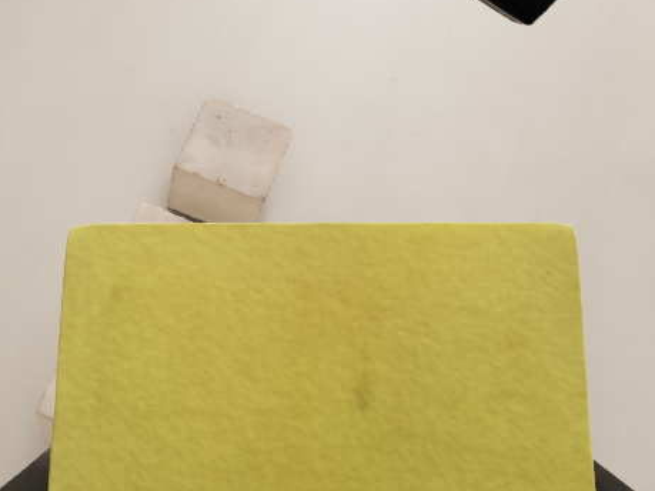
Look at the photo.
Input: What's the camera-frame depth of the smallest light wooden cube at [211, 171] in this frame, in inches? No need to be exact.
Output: approximately 13 inches
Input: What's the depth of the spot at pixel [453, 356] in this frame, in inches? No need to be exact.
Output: approximately 4 inches
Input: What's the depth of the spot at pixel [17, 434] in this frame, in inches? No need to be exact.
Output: approximately 12 inches
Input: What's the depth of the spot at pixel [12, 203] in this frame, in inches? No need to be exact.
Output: approximately 13 inches
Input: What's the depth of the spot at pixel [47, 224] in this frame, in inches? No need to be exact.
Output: approximately 14 inches
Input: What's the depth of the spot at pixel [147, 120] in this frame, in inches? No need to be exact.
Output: approximately 15 inches
